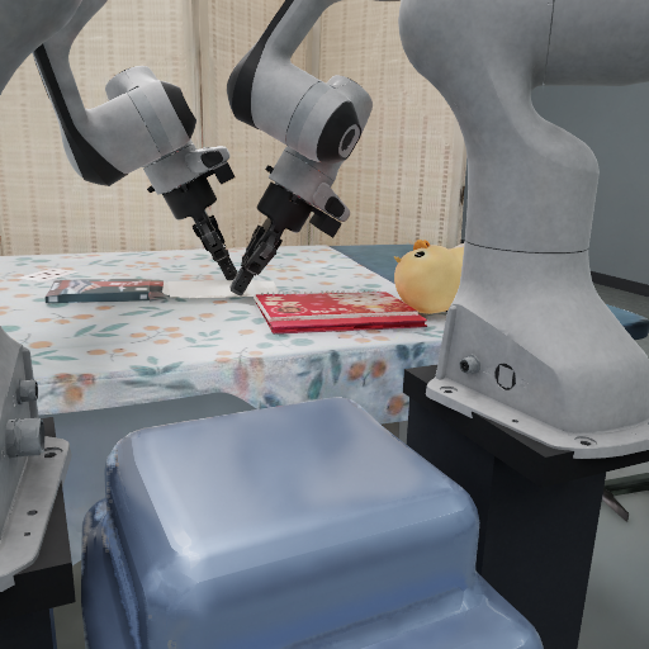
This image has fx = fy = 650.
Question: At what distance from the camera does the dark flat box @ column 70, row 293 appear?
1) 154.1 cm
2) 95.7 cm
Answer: 2)

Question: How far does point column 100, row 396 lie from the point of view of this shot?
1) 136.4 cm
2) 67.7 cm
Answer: 2)

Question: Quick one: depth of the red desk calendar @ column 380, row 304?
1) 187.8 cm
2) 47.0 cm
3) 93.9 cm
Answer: 3)

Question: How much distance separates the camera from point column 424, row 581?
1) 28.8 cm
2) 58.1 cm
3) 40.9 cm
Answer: 3)

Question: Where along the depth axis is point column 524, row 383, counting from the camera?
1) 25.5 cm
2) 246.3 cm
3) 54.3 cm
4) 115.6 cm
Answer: 3)

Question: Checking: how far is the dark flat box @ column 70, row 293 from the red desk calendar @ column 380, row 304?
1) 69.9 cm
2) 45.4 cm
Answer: 2)

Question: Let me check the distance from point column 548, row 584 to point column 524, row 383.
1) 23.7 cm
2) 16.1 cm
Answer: 1)

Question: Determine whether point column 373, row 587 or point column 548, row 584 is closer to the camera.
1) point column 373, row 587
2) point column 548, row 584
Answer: 1)

